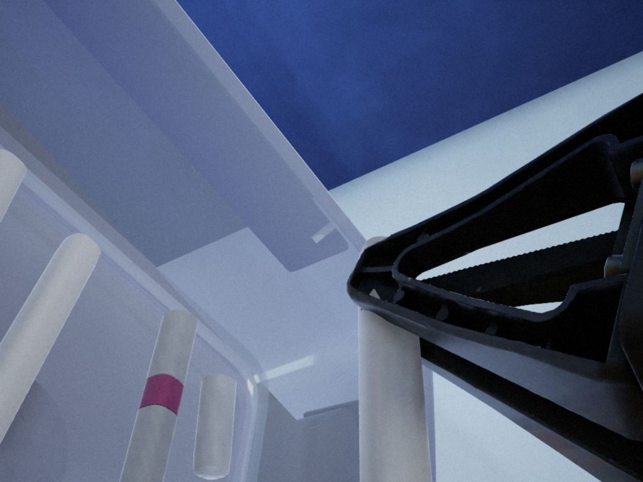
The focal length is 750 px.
**Question:** 0.3 meters — is the white marker located at column 395, row 414 closer than that to the camera? (Y/N)
**Answer:** Y

**Question:** is the spot at column 529, row 29 nearer to camera compared to the spot at column 585, row 408
(Y/N)
**Answer:** N

**Question:** how far is the white marker located at column 395, row 414 from the spot at column 384, row 428 in real life
**Answer:** 0.004 meters

**Question:** How far does the camera sit from the spot at column 631, row 293?
**Answer:** 0.092 meters

**Question:** Is the spot at column 385, row 26 farther from the camera than the spot at column 601, row 327, or is it the other way around?
**Answer:** The spot at column 385, row 26

**Question:** Does the spot at column 614, row 51 fall at a range of less than 0.14 meters from the camera? (Y/N)
**Answer:** N

**Question:** Camera distance of the spot at column 384, row 428?
**Answer:** 0.140 meters

